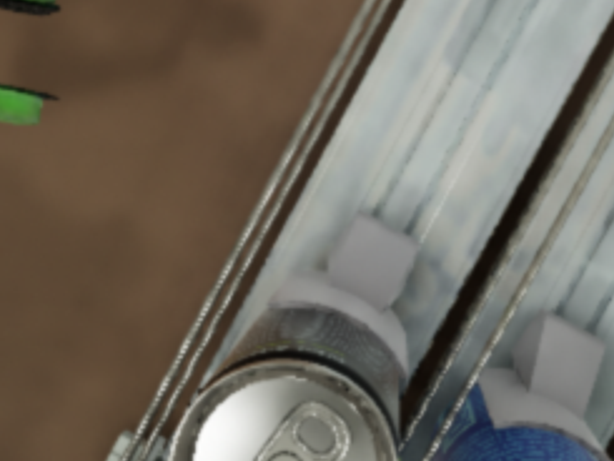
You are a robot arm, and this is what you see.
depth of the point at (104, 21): 0.327 m
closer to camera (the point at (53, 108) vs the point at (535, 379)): the point at (535, 379)
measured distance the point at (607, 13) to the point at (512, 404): 0.139 m
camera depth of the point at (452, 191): 0.311 m
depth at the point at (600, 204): 0.306 m
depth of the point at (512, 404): 0.269 m
